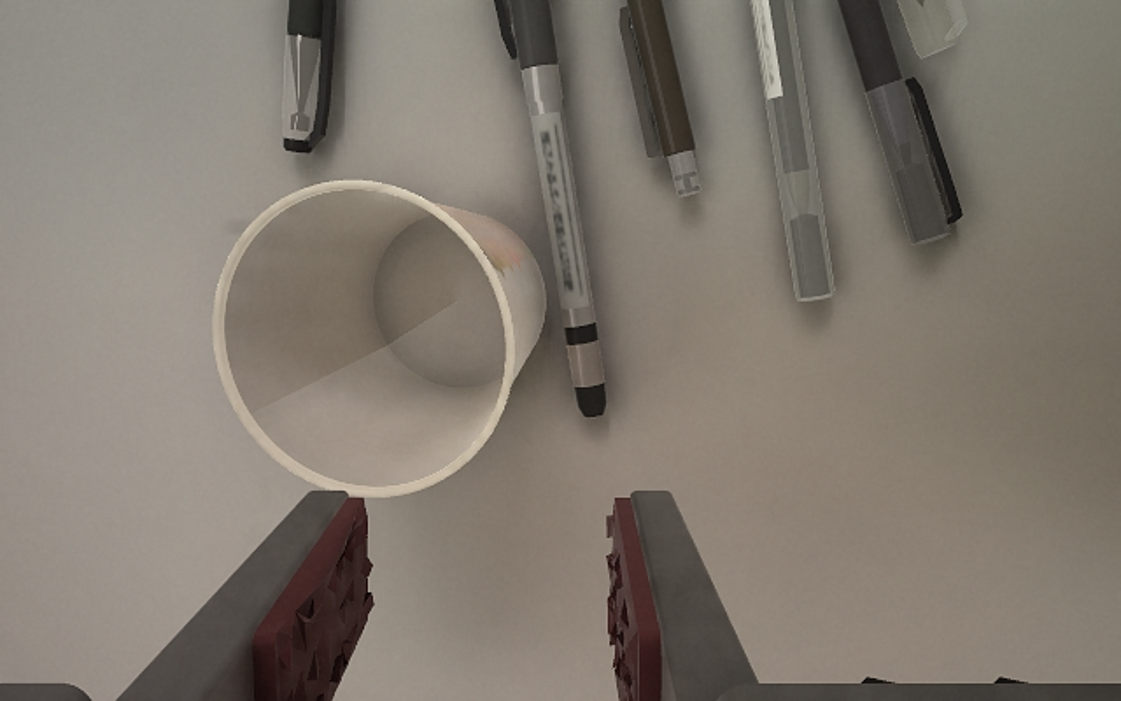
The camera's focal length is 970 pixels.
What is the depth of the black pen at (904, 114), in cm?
22.1
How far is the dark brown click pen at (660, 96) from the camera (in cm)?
24.8
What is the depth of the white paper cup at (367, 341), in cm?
23.9
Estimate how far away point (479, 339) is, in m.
0.275
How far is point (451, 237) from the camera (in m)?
0.271
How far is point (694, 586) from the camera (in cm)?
9.4
